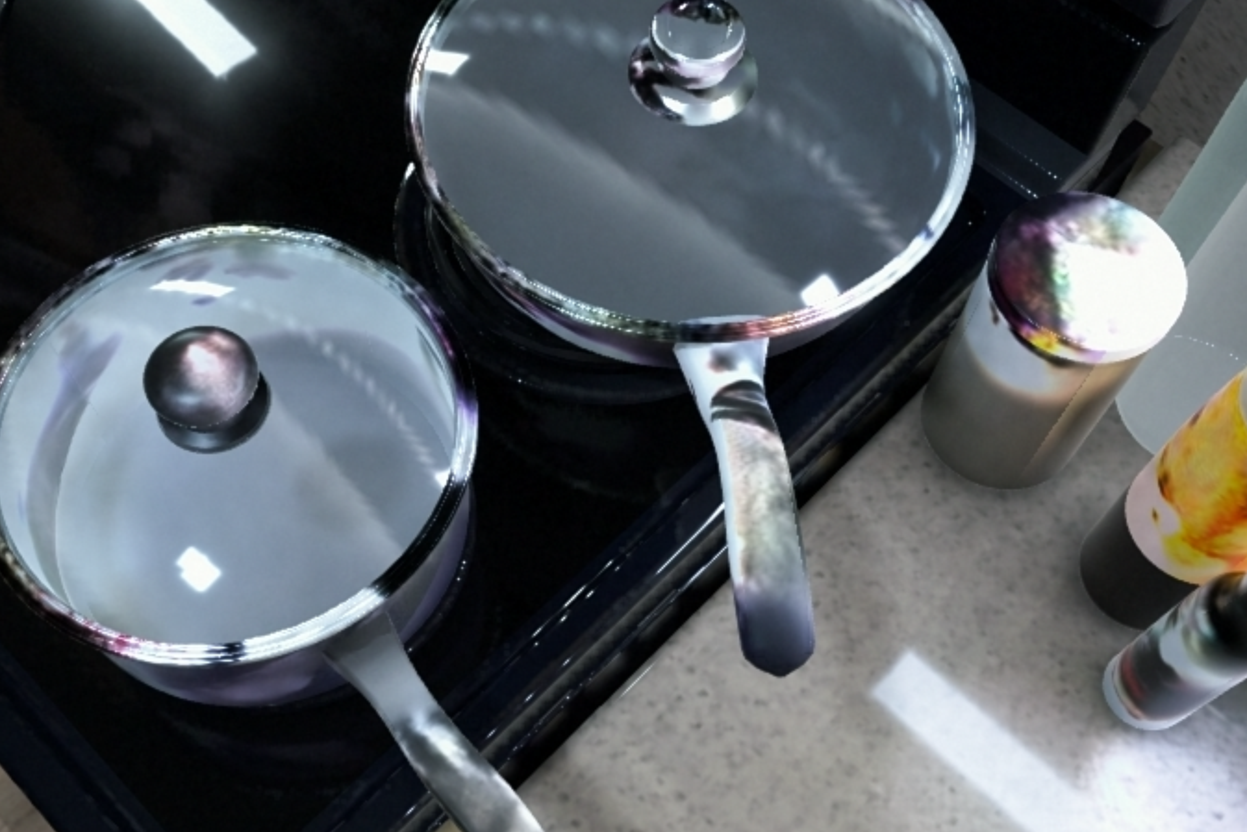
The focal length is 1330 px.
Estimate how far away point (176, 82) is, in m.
0.731
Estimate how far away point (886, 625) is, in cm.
65.1
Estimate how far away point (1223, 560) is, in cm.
56.3
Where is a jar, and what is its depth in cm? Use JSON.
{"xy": [1088, 288], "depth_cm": 57.0}
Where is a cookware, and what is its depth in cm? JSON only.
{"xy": [134, 503], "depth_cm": 49.2}
